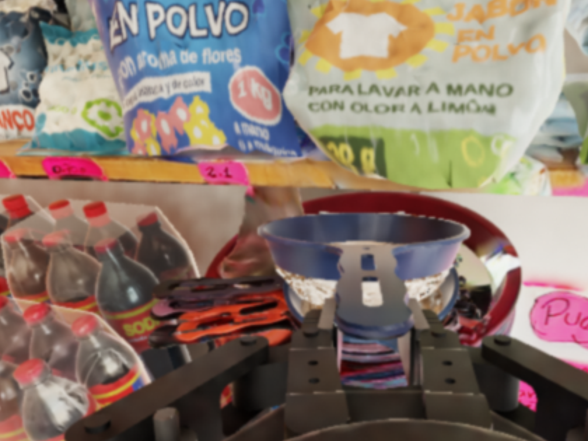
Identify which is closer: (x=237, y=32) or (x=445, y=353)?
(x=445, y=353)

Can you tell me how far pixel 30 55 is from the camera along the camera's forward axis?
0.50m

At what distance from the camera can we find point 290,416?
0.08 meters

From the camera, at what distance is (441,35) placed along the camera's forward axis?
0.25 metres

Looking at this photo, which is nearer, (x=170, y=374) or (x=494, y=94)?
(x=170, y=374)

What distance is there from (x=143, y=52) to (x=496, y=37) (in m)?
0.25

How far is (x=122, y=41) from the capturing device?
1.193 ft

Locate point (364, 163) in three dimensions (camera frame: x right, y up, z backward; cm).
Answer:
(4.8, 3.7, -29.4)

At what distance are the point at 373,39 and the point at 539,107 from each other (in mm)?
104

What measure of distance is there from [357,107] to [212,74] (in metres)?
0.12

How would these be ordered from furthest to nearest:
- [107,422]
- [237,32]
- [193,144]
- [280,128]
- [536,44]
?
1. [193,144]
2. [280,128]
3. [237,32]
4. [536,44]
5. [107,422]

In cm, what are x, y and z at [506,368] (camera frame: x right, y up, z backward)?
(5.9, -4.1, -11.6)

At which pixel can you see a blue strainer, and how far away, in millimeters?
(364, 247), 246 millimeters

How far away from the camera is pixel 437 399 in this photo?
3.30 inches

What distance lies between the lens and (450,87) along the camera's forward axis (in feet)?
0.81

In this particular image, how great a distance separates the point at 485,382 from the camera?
0.404ft

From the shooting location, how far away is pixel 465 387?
9.2 cm

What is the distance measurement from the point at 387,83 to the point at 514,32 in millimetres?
74

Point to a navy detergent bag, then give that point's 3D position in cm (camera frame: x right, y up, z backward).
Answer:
(7, 59), at (-27.7, 15.7, -49.9)
